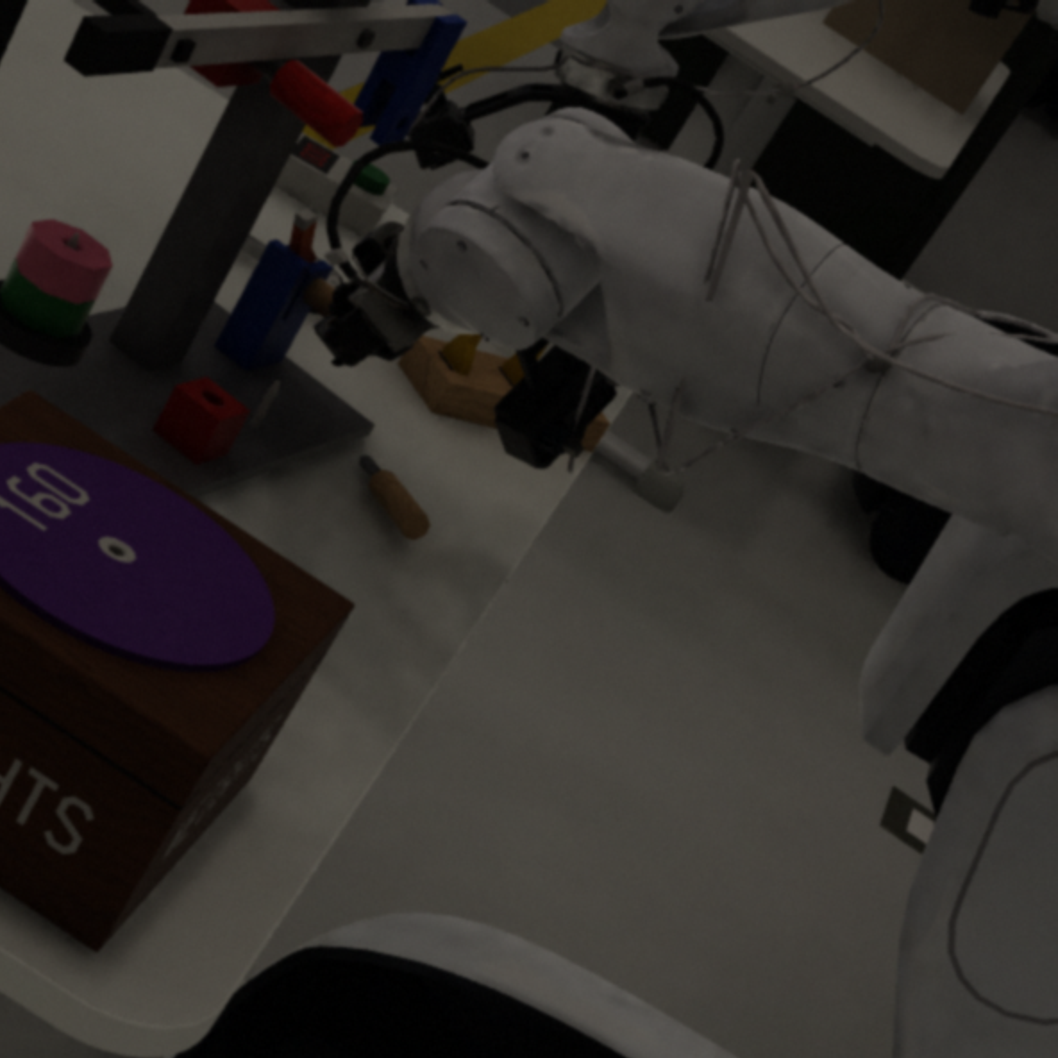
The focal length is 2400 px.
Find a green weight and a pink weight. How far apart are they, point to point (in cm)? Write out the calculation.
Green weight: at (67, 315), depth ≈ 114.5 cm
Pink weight: at (59, 274), depth ≈ 113.0 cm
Offset in the image plane ≈ 1.7 cm
Depth offset = 114.5 − 113.0 = 1.5 cm
Total distance = √(offset in the image plane² + depth offset²) = √(1.7² + 1.5²) = 2.3 cm
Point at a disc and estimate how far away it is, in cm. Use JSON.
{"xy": [195, 578], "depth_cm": 96.8}
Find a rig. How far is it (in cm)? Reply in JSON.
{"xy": [170, 394], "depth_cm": 132.7}
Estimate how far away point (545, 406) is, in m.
1.294
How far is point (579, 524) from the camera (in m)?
3.261
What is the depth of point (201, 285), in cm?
131.7
